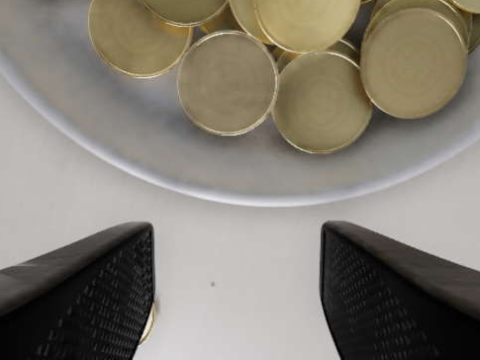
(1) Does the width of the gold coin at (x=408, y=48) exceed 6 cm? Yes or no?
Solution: No.
